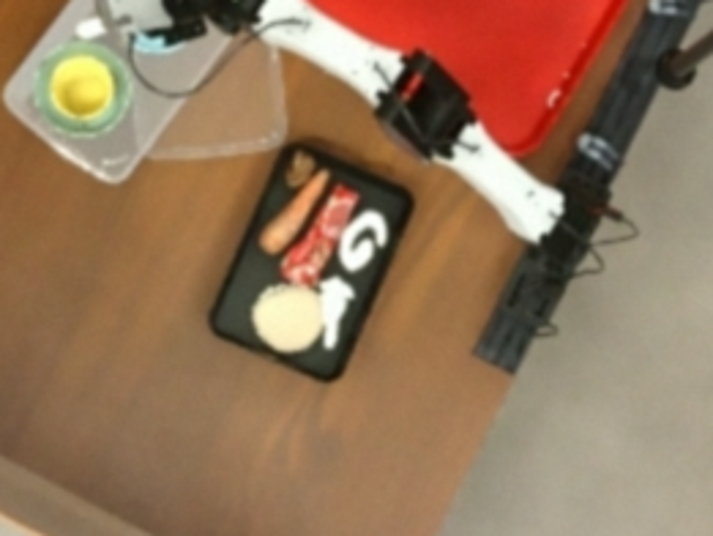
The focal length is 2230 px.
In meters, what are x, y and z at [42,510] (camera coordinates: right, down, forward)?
(-0.331, 0.255, 2.339)

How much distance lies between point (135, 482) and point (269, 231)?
358mm

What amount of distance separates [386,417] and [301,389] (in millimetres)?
113

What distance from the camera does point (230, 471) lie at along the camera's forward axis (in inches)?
110.60

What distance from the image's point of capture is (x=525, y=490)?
142.27 inches

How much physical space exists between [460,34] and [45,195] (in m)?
0.57

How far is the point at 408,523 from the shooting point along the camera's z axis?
111.26 inches

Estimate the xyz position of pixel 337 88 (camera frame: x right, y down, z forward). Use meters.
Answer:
(-0.025, -0.229, 2.855)

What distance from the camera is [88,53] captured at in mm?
2804

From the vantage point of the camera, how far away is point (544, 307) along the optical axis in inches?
111.07

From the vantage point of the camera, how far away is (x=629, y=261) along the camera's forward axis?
143.92 inches

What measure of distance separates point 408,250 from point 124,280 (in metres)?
0.36

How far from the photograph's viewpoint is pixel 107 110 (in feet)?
9.24

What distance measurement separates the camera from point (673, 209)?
3.67 m
